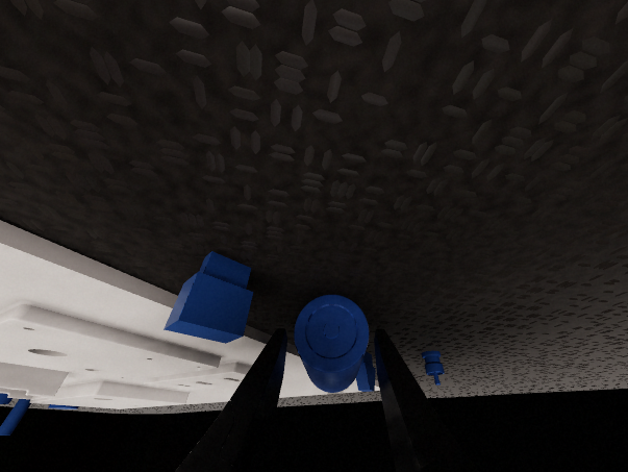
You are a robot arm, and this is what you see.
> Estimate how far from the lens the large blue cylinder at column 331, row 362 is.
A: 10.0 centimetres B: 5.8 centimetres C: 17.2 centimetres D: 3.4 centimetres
A: 10.0 centimetres
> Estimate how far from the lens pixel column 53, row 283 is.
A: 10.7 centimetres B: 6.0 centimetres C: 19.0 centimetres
A: 10.7 centimetres
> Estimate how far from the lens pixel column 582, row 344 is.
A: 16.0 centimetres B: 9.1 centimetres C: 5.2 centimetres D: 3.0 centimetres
A: 16.0 centimetres
